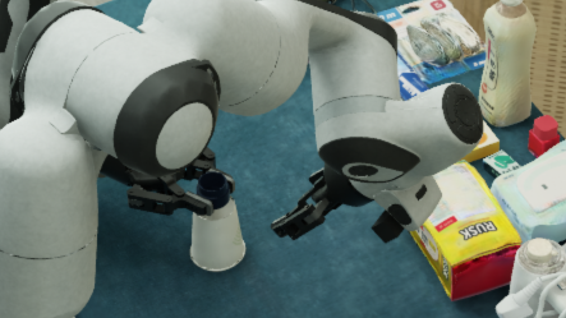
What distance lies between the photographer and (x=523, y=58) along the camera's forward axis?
254.0 centimetres

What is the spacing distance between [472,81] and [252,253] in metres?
0.45

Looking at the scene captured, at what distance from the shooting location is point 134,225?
8.211 ft

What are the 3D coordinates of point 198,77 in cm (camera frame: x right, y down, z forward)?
(-7.6, -7.3, 170.7)

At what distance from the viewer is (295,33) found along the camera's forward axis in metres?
1.87

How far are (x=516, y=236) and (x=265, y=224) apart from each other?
34.0cm

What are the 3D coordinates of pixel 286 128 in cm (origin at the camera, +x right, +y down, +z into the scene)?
(0.5, -4.2, 262.8)

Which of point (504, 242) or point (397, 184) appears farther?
point (504, 242)

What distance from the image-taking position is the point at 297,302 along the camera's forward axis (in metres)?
2.40

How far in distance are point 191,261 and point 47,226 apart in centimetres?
74.7

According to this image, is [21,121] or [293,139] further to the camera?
[293,139]

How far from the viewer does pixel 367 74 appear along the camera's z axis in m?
2.04

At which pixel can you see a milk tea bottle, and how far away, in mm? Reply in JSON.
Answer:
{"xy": [507, 45], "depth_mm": 2511}

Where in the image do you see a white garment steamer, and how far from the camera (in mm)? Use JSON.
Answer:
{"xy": [518, 305], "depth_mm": 2287}

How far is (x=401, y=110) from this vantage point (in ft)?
6.67

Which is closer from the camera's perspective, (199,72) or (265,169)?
(199,72)

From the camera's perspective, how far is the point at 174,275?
2.44 meters

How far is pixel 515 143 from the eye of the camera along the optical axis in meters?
2.59

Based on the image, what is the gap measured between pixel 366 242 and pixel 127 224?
316mm
